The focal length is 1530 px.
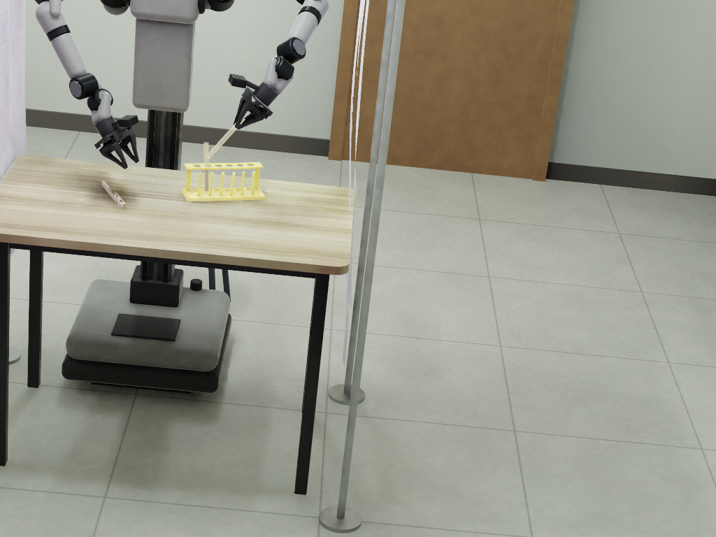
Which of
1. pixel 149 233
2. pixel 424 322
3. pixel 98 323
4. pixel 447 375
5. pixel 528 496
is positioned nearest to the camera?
pixel 149 233

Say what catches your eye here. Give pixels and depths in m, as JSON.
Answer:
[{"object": "yellow test tube rack", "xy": [250, 194], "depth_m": 4.418}]

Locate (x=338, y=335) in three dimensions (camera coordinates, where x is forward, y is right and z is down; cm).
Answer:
(534.0, -6.7, 23.3)

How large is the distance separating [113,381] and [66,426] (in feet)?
0.78

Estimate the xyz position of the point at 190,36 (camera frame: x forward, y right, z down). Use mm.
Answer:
(4486, -491, -682)

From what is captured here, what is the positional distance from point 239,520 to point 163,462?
35.9 centimetres

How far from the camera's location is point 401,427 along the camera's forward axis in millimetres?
4790

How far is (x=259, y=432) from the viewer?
4671 mm

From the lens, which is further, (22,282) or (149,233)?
(22,282)

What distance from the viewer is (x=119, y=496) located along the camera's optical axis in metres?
4.27

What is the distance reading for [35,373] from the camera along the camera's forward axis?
4756 millimetres

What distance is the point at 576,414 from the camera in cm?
498.6

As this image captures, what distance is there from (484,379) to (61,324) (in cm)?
144.4

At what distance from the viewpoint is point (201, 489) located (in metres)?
4.34

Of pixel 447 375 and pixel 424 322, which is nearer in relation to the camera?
pixel 447 375

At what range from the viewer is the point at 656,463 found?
4.75 m

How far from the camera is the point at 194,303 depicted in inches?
197.08

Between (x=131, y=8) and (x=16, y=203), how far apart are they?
0.68 meters
